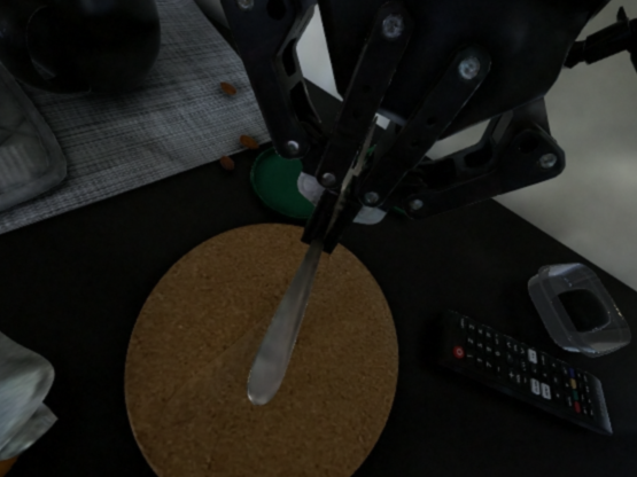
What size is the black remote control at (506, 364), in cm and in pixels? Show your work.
Real size ≈ 16.8 cm
Opposite edges: (433, 332), (605, 408)
Size in pixels = √((605 − 433)² + (408 − 332)²) = 188 px
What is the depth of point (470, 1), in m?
0.083
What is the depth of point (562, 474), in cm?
24.0
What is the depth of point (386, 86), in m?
0.094
